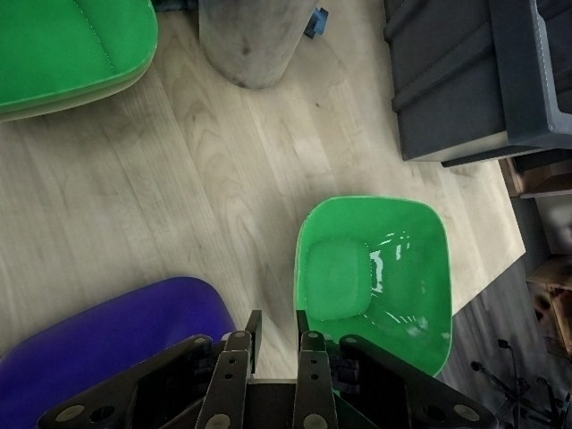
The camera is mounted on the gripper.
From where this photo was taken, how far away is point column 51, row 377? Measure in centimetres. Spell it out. Fourteen centimetres.
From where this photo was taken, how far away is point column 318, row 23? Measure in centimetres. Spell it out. Twenty-eight centimetres.
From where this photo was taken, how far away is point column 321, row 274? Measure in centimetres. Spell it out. Twenty-eight centimetres.
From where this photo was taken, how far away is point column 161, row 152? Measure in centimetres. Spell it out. Twenty-three centimetres.
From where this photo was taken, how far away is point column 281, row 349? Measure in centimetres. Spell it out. Twenty-six centimetres.
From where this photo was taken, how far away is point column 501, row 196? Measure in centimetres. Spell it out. Forty-five centimetres.
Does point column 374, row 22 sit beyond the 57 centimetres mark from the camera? Nope.
